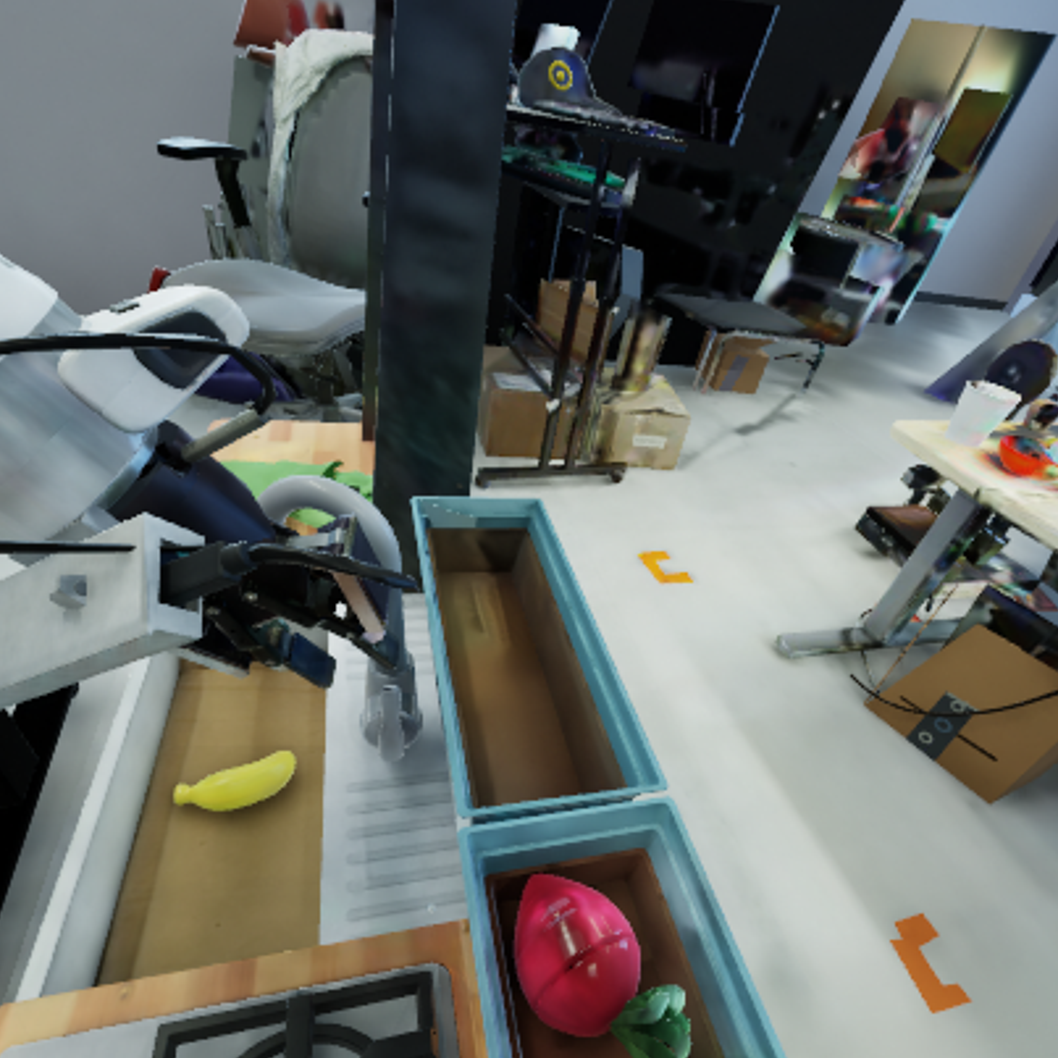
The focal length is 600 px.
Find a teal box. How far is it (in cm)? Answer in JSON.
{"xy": [494, 560], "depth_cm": 48.7}
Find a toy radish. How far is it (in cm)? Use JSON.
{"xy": [586, 946], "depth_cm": 22.6}
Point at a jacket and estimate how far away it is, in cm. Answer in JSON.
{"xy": [311, 51], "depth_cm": 152.3}
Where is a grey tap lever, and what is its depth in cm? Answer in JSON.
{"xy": [379, 733], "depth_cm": 42.0}
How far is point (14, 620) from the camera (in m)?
0.193
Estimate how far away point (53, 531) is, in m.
0.218
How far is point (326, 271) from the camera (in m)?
1.799
